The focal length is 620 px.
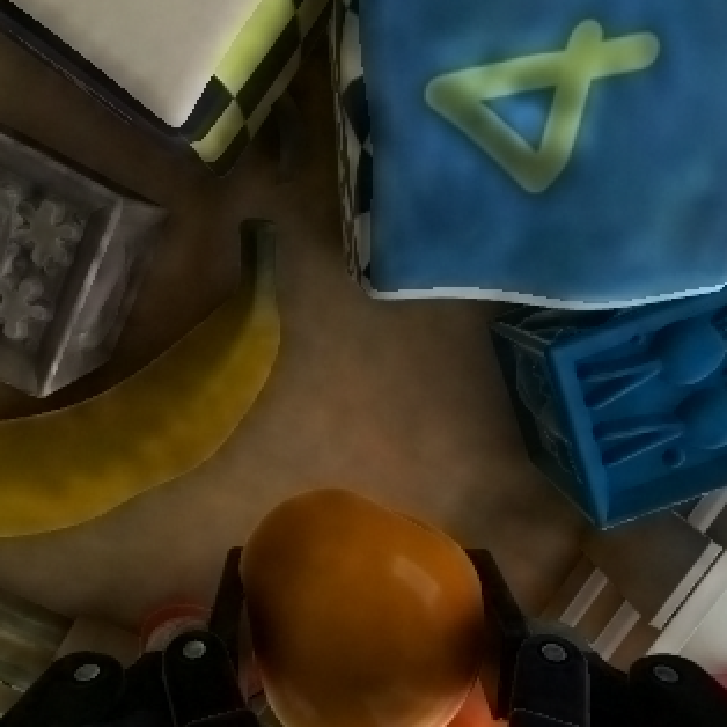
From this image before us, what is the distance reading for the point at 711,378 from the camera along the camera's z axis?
16.7 cm

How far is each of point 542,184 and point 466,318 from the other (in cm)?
8.6

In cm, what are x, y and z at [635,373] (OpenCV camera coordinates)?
(6.8, 0.4, 16.2)

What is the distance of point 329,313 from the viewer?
0.20m

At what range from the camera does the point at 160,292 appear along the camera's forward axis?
19.8cm

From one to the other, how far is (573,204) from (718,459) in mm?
90

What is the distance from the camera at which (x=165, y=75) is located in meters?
0.11

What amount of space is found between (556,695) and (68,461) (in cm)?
13.8

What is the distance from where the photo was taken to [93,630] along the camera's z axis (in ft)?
0.69

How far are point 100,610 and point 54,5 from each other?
0.636ft

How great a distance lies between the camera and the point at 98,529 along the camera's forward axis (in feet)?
0.69

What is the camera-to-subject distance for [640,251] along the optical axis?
0.13 meters

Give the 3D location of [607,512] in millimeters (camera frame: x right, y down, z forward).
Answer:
(65, 41, 168)

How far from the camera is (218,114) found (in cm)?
13.1
